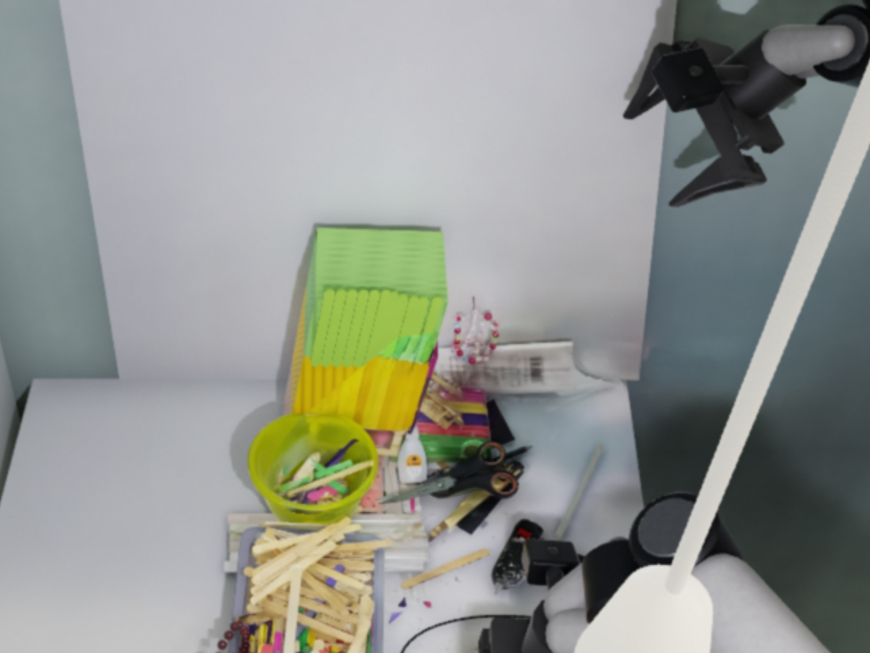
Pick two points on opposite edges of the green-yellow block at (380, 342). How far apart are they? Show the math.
Real size ≈ 15.0 cm
Opposite edges: (298, 327), (437, 354)
Apparent size = √((437 - 298)² + (354 - 327)²) = 142 px
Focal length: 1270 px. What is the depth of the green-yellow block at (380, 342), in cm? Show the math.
Distance = focal length × real size / apparent size = 1270 × 15.0 / 142 = 134.2 cm
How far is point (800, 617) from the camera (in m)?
1.95
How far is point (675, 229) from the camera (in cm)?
132.3
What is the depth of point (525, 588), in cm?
129.0
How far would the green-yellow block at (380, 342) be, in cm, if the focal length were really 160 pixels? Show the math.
Distance = focal length × real size / apparent size = 160 × 15.0 / 142 = 16.9 cm
